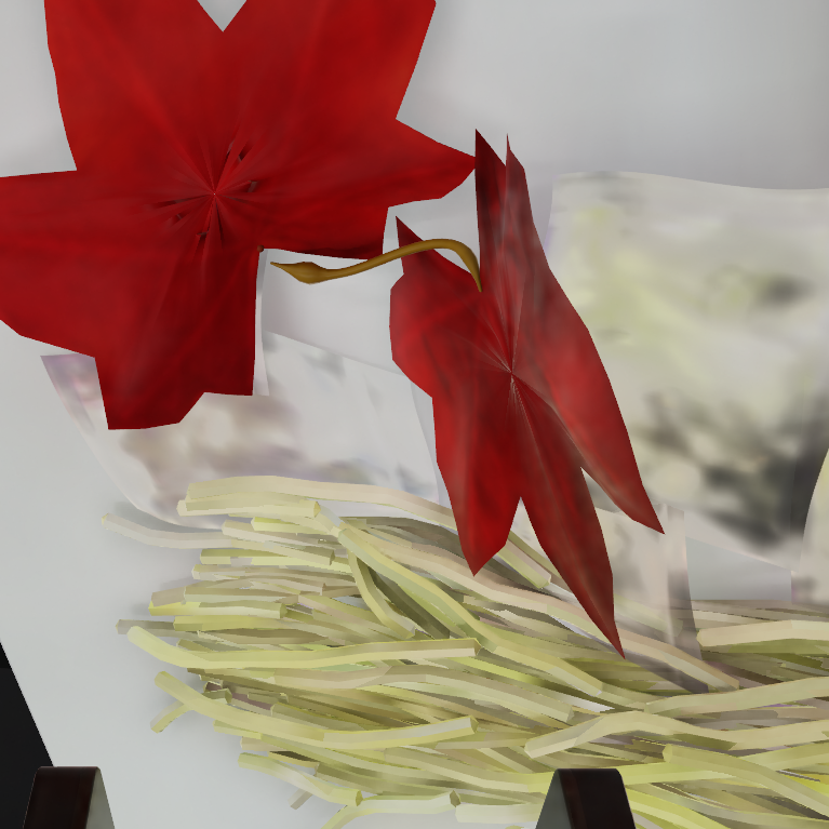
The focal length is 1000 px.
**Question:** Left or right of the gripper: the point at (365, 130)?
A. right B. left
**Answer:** A. right

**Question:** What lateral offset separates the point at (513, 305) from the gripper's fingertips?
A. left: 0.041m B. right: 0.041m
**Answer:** B. right: 0.041m

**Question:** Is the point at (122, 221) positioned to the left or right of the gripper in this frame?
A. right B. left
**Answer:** B. left

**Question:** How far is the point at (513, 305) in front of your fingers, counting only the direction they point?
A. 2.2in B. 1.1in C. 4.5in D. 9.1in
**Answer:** C. 4.5in

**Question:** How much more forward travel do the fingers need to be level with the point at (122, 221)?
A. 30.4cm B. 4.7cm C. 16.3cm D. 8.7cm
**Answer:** C. 16.3cm

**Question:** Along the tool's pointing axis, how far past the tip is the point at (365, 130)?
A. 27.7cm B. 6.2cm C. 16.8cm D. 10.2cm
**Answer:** C. 16.8cm

